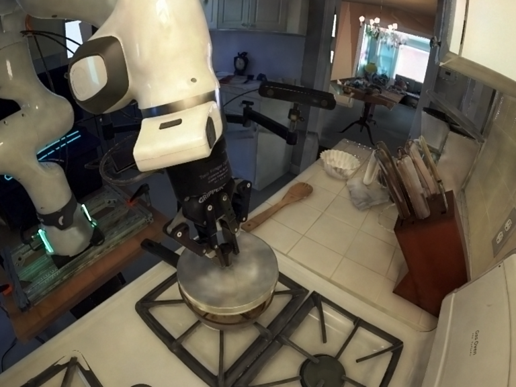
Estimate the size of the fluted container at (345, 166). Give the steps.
Actual size ≈ 11.9 cm
Edges: (321, 160), (356, 169)
Size in pixels = √((356 − 321)² + (169 − 160)²) = 36 px
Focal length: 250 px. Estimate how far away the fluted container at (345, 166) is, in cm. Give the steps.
Distance from the camera = focal length × actual size ÷ size in pixels = 250 × 11.9 ÷ 36 = 82.6 cm
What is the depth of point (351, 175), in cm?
84.9
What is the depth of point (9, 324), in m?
0.91
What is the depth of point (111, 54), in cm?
18.0
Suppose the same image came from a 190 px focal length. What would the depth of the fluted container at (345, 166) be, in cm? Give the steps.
Distance from the camera = focal length × actual size ÷ size in pixels = 190 × 11.9 ÷ 36 = 62.8 cm
